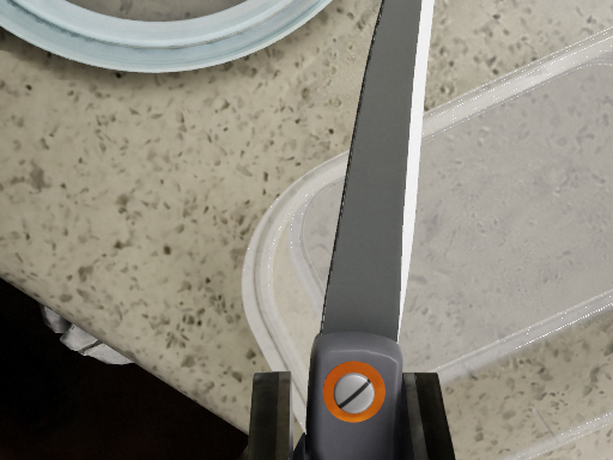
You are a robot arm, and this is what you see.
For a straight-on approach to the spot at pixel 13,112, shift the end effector 12.0cm to the left and 0.0cm up.
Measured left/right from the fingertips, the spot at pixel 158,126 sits 6.5cm to the left.
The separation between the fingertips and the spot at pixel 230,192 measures 15.7cm.
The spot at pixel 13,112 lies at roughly 27.7cm from the camera.
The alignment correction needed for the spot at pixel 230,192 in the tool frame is 3.8cm to the left and 3.2cm down.
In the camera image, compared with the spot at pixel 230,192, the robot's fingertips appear lower.
